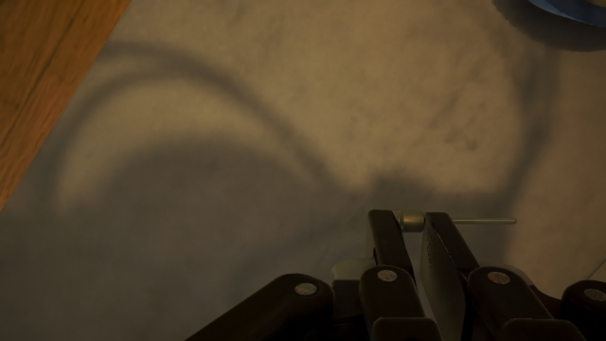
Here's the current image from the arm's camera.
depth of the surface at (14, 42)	37 in.
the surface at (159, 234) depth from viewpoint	10 in.
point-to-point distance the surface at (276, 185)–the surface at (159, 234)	2 in.
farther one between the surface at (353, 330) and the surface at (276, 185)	The surface at (276, 185).
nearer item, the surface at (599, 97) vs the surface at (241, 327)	The surface at (241, 327).
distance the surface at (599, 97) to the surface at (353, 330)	6 in.
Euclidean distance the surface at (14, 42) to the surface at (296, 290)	39 in.
